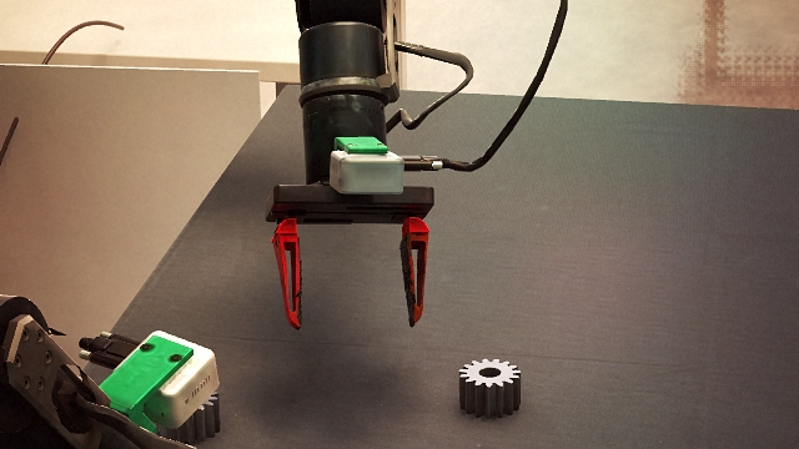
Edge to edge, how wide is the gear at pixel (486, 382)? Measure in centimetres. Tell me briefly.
About 4 centimeters, judging by the image.
